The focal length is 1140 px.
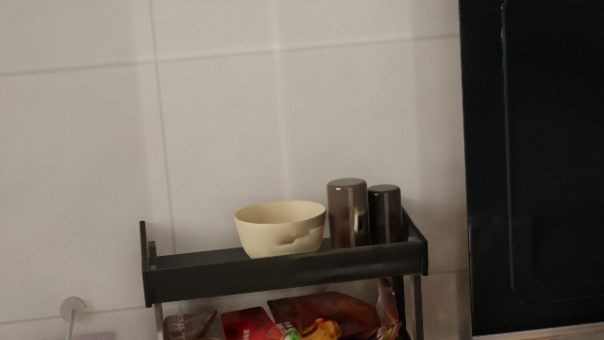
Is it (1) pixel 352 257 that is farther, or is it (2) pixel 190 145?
(2) pixel 190 145

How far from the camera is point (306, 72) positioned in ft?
4.52

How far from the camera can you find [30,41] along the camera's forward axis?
132.2cm

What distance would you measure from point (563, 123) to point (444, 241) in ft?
0.74

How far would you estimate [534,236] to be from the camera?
1.35 metres

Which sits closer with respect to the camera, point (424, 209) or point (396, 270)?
point (396, 270)

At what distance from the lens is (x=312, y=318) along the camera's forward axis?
1340mm

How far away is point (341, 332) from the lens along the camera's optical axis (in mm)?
1317

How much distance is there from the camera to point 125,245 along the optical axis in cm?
138.8

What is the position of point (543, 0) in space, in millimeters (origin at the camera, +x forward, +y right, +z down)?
(1292, 274, -192)

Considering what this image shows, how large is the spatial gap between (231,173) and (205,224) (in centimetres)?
7.1

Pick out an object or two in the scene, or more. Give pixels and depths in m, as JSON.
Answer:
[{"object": "black wall spice rack", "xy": [394, 257], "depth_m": 1.274}, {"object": "dark jar", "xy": [357, 230], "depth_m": 1.295}]

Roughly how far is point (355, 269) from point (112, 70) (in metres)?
0.37

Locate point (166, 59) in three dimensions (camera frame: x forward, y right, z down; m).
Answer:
(1.350, -0.161, -0.130)

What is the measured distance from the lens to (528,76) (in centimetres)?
130.8

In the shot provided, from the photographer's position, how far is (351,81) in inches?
54.64

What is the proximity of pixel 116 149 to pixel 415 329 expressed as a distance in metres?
0.41

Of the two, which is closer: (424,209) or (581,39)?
(581,39)
